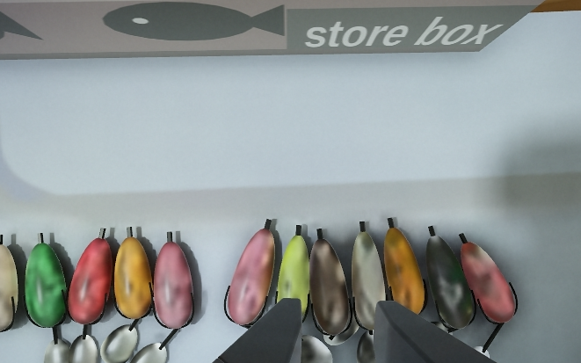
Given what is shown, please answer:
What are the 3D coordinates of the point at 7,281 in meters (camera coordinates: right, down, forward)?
(-0.112, 0.040, 0.200)

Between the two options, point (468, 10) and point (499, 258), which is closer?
point (468, 10)

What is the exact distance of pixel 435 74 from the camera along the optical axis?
0.219 meters

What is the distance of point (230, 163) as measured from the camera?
21.5cm

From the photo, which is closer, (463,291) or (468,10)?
(468,10)

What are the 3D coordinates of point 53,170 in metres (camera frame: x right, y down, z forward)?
(-0.100, -0.005, 0.214)

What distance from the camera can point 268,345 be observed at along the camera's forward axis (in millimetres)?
79

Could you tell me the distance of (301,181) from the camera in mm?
214

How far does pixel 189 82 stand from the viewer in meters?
0.218

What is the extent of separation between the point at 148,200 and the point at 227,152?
1.52 inches

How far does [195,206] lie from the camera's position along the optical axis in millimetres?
212

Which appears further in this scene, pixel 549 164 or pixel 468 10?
pixel 549 164

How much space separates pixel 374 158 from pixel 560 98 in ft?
0.282

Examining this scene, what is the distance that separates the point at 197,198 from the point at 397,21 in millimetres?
106

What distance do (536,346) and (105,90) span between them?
212mm

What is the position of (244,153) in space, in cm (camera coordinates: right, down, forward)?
(-2.0, -1.2, 21.5)

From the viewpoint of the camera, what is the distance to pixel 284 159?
21.5 cm

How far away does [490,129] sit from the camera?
0.217 metres

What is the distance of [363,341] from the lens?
0.669 ft

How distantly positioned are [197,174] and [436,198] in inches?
4.02

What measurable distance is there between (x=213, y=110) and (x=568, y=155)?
6.07 inches
